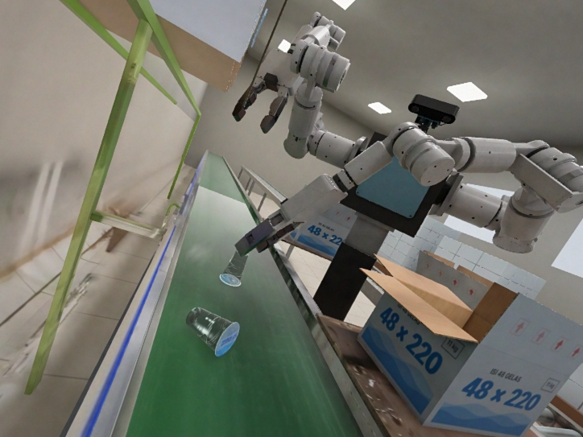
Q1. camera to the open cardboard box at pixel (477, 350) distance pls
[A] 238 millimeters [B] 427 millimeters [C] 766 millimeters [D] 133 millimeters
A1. B

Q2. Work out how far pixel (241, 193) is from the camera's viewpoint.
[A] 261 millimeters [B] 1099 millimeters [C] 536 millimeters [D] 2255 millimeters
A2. D

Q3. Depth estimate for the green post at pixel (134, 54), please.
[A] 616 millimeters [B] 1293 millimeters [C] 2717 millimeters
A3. A

